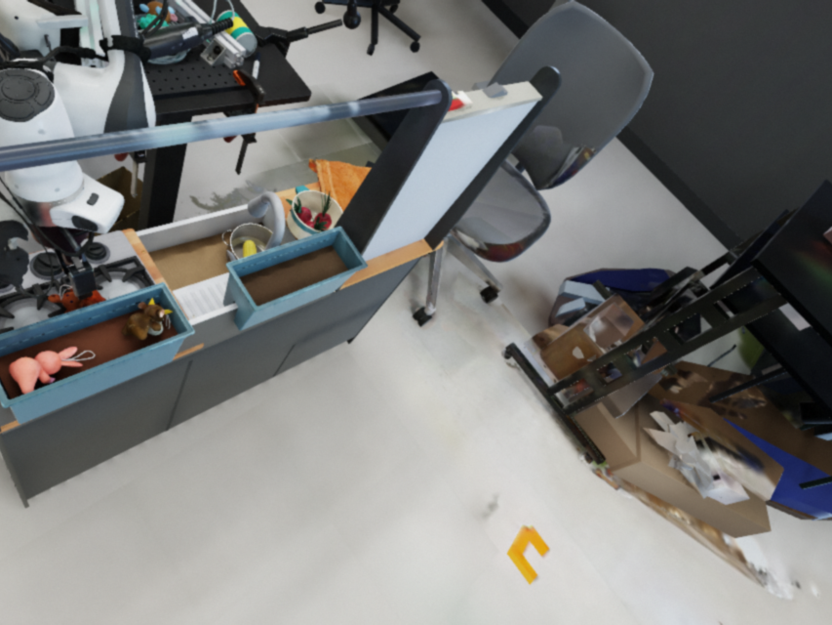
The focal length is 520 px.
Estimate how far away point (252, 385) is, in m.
1.518
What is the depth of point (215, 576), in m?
1.305
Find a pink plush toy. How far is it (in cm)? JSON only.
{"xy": [51, 361], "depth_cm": 70.9}
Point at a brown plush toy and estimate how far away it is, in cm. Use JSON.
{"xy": [151, 316], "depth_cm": 79.8}
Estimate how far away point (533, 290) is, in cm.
239.7
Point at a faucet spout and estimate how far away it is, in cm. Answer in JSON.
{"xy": [263, 202], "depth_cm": 99.2}
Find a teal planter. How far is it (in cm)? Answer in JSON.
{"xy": [310, 276], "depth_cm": 101.2}
